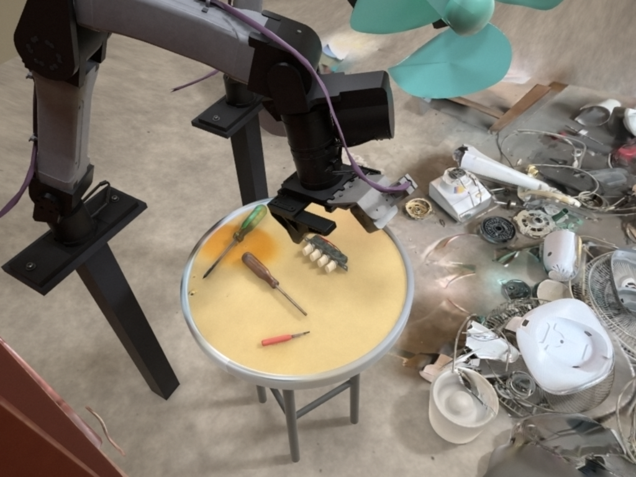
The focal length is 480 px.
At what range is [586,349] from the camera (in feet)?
3.889

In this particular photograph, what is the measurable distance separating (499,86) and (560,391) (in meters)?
1.459

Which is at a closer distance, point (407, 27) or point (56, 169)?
point (56, 169)

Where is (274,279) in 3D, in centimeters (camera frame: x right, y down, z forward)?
(-7.1, 6.6, 76.7)

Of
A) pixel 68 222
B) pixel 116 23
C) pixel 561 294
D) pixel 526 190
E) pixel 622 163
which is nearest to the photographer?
pixel 116 23

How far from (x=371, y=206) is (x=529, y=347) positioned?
0.849 m

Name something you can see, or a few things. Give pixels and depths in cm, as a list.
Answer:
- translucent white round container [469,397]: 112.9 cm
- teal fan blade [479,58]: 84.5 cm
- white boxy fan component [456,199]: 160.5 cm
- grey push button switch block [324,249]: 80.8 cm

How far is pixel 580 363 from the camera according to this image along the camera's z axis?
3.797 ft

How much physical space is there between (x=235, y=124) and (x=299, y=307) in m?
0.469

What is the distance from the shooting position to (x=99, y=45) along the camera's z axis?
542 mm

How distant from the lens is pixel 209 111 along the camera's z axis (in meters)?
1.027

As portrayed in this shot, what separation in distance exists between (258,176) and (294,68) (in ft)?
2.467

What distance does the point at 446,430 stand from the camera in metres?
1.104

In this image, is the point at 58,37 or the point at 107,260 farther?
the point at 107,260

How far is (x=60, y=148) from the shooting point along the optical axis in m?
0.625

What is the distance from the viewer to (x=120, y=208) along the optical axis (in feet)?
2.723

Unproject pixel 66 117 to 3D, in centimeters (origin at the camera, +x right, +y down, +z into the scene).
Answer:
(-30.9, -14.9, 58.5)

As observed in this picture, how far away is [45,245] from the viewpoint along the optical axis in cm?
77.4
